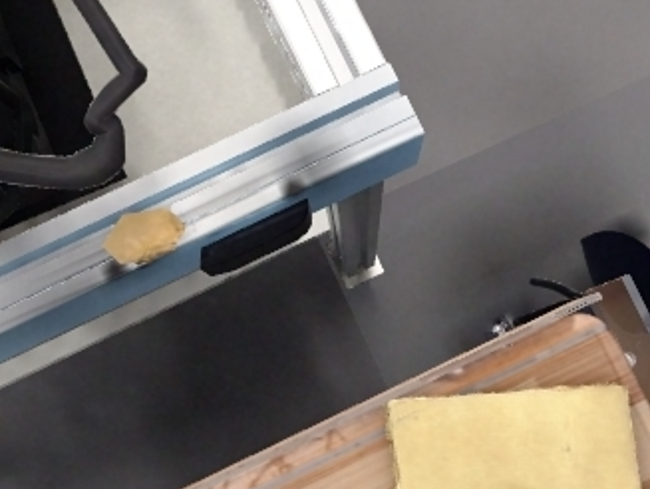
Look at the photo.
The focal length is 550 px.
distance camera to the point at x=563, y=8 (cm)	86.9
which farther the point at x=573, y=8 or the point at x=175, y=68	point at x=573, y=8
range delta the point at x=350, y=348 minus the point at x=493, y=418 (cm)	53.7
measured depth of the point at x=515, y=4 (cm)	87.6
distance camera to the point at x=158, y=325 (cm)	79.5
